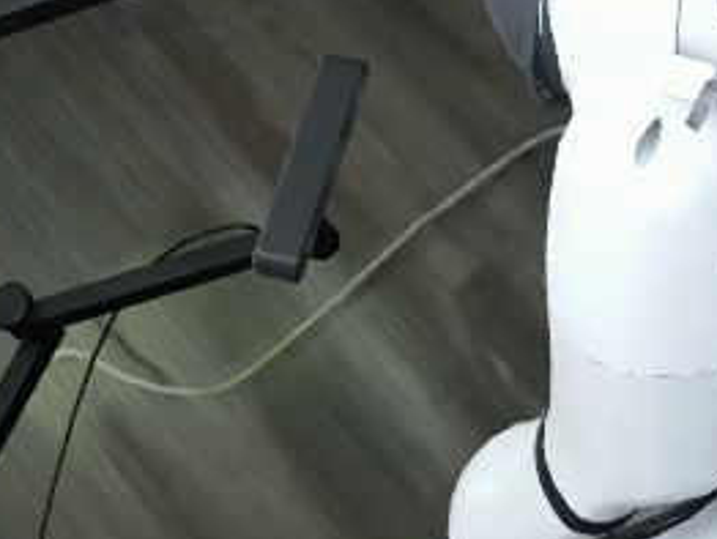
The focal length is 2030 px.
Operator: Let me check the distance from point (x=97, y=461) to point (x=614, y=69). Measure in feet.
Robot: 6.4 ft
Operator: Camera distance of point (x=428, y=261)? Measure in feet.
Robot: 8.9 ft
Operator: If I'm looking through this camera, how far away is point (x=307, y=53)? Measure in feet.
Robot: 9.7 ft
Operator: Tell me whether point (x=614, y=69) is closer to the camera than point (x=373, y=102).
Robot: yes
